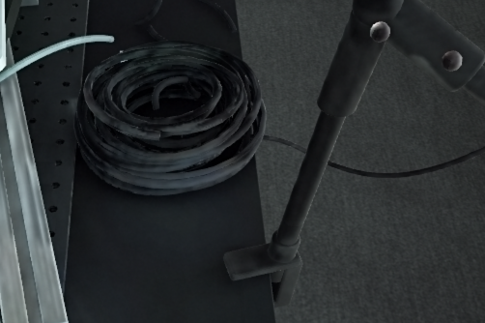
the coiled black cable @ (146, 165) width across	16.1 centimeters
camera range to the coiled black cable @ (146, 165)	59.2 centimeters
